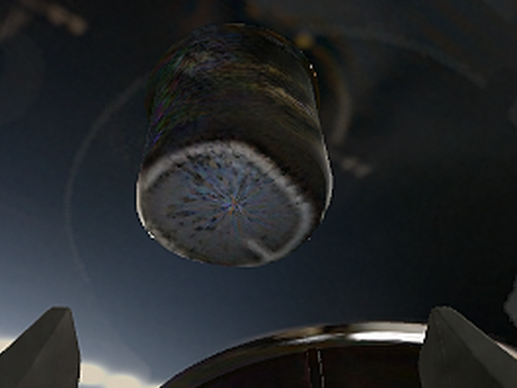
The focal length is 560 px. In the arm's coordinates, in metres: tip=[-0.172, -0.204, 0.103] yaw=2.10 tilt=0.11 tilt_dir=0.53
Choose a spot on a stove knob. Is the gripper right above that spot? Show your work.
Stove knob: at (262, 203)
Spot straight below the gripper: (245, 191)
Gap right in the image ~ 0.004 m
Gap up in the image ~ -0.003 m
Image right, in the arm's axes = (cos(yaw), sin(yaw)) = (cos(2.10), sin(2.10)) = (-0.505, 0.863)
Image up, in the arm's axes = (-sin(yaw), cos(yaw)) = (-0.863, -0.505)
Move = gap right * image right + gap up * image up = 0.004 * (-0.505, 0.863) + (-0.003) * (-0.863, -0.505) = (0.001, 0.005) m
Target = tip + move = (-0.172, -0.204) + (0.001, 0.005) = (-0.171, -0.199) m
Length of the move = sqrt(0.001**2 + 0.005**2) = 0.005 m
Lined up (within 0.02 m)? 0.005 < 0.02, so yes
